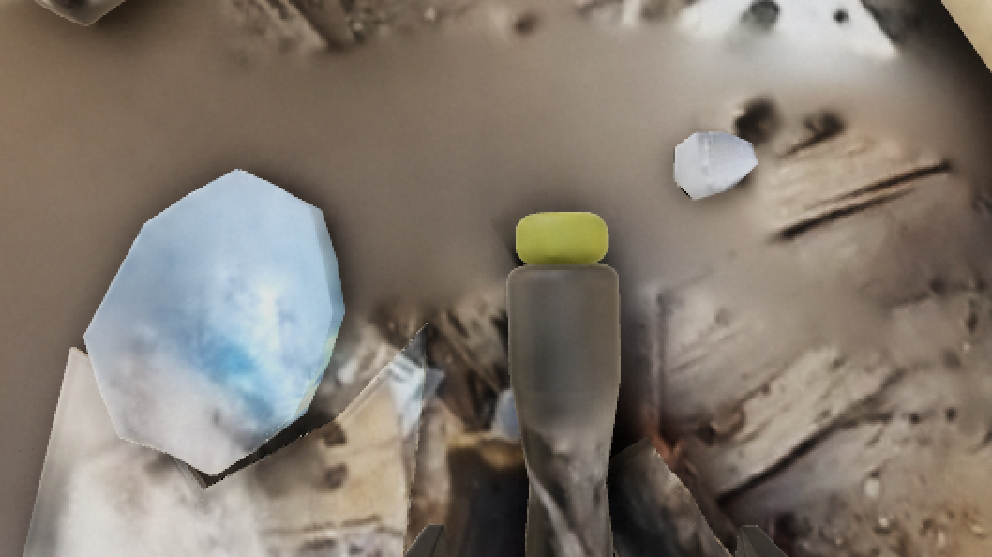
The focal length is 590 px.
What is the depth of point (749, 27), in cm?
17.9
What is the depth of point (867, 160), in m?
0.174
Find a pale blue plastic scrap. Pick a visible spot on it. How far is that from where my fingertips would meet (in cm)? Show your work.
Where the fingertips would meet: pixel (591, 548), depth ≈ 10.5 cm
Pale blue plastic scrap: pixel (209, 349), depth ≈ 15.1 cm
Forward = object depth - fingertip depth = 15.1 - 10.5 = 4.6 cm
Right of the fingertips ≈ -9.5 cm
Down from the fingertips ≈ -2.3 cm
Straight-line distance = √(forward² + right² + down²) = √(4.6² + (-9.5)² + (-2.3)²) = 10.8 cm
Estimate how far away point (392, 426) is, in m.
0.157
